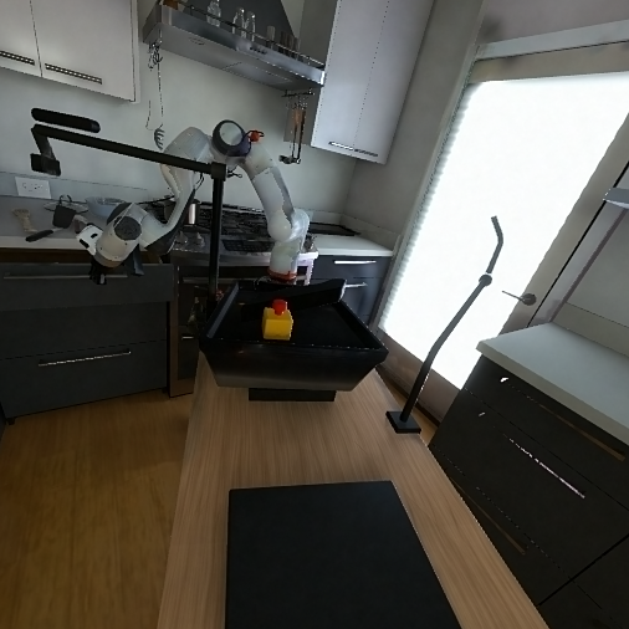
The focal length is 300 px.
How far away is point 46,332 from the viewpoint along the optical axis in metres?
1.18

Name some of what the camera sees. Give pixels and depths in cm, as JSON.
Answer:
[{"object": "white cabinet door", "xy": [385, 118], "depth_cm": 192.6}, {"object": "counter drawer", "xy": [66, 376], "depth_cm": 130.7}]

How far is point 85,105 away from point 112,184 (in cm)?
35.4

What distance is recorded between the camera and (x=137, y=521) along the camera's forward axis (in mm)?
1107

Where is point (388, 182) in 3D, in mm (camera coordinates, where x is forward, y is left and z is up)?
(2092, -491, 906)

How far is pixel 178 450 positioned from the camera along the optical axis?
4.578 ft

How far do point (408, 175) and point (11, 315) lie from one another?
215.5 cm

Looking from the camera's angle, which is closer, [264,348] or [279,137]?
[264,348]

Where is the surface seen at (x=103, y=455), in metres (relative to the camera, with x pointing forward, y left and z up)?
(1.287, 0.949, -0.632)

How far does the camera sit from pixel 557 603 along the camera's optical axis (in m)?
0.96

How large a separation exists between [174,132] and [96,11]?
569 millimetres

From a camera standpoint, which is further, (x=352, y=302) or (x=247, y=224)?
(x=352, y=302)

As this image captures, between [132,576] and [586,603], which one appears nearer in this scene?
[586,603]

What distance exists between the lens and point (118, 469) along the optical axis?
4.111 feet

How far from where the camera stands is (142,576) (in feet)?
3.21

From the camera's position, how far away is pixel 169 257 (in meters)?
1.27

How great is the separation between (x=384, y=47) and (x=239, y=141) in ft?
4.51

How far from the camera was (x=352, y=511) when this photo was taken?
56.7 cm
